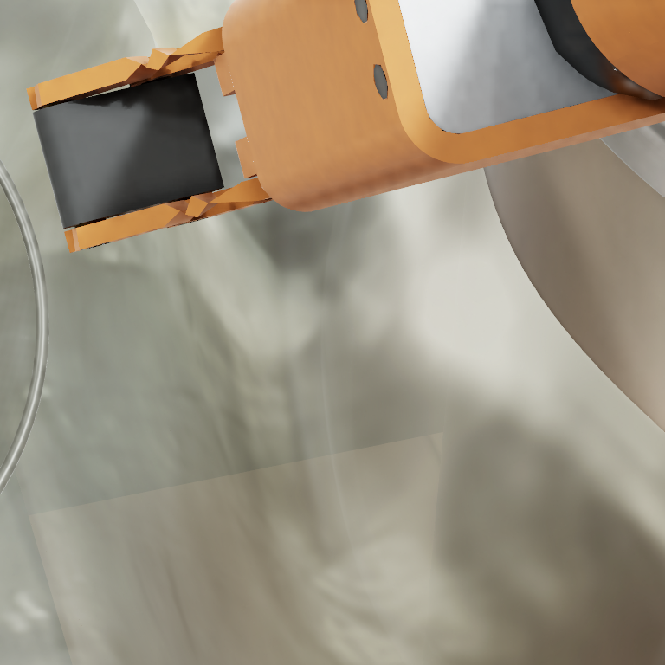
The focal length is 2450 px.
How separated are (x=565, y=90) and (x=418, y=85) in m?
0.022

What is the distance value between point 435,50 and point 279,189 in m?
0.073

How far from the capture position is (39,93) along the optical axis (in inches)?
17.61

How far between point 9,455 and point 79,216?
0.372 metres

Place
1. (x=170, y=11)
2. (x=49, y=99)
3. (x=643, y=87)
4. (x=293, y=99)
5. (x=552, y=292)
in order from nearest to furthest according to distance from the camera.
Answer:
(x=643, y=87)
(x=293, y=99)
(x=49, y=99)
(x=170, y=11)
(x=552, y=292)

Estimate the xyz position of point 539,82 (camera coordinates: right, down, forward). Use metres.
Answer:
(0.030, -0.036, 0.352)

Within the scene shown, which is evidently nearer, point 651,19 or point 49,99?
point 651,19

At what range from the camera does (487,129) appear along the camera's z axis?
0.349 metres

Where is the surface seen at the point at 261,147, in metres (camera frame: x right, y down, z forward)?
(-0.012, -0.031, 0.415)

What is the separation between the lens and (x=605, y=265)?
86.4 centimetres

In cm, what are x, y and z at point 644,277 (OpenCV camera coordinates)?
(10.8, -1.9, 84.4)

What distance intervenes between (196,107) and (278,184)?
0.047 meters

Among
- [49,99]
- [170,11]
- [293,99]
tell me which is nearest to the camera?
[293,99]

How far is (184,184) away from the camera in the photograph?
453mm

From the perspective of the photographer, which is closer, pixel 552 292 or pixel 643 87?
pixel 643 87

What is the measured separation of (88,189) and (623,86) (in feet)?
0.428

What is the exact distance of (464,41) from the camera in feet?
1.144

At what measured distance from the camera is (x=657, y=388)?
2.840ft

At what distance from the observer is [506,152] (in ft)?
1.147

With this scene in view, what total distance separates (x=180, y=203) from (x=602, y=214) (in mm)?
426

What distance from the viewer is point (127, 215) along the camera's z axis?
444 millimetres

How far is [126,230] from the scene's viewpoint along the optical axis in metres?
0.444

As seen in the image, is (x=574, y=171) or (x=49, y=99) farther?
(x=574, y=171)
